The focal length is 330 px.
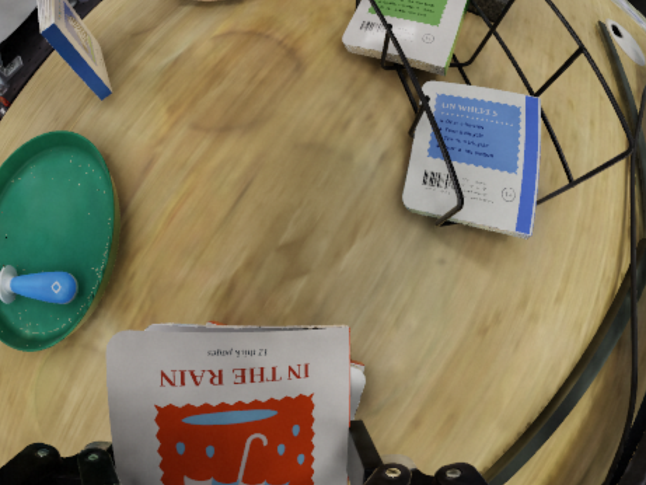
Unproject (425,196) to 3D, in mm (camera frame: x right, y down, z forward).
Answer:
(67, -29, 205)

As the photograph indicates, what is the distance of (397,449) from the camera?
0.186 m

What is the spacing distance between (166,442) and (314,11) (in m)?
0.331

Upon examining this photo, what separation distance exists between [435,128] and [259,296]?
14.8cm

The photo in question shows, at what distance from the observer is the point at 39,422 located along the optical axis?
0.172 meters

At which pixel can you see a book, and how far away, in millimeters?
[69,38], 158 millimeters

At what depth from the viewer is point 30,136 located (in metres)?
0.222

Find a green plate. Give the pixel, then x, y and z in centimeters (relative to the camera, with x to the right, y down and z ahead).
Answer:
[56, 223], at (-21.3, -1.3, 20.0)

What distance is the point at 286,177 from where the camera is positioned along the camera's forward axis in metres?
0.219

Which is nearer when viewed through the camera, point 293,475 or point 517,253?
point 293,475

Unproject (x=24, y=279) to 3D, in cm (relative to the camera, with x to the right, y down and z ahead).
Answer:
(-22.3, 3.2, 17.2)

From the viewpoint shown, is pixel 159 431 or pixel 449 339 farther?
pixel 449 339

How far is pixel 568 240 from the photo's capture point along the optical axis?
218 millimetres

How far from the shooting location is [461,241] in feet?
0.704

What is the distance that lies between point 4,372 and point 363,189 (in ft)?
1.153

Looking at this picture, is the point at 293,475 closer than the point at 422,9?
Yes

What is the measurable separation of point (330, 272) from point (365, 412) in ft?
0.312

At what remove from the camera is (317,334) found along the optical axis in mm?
119

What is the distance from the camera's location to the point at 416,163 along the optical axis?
210 mm
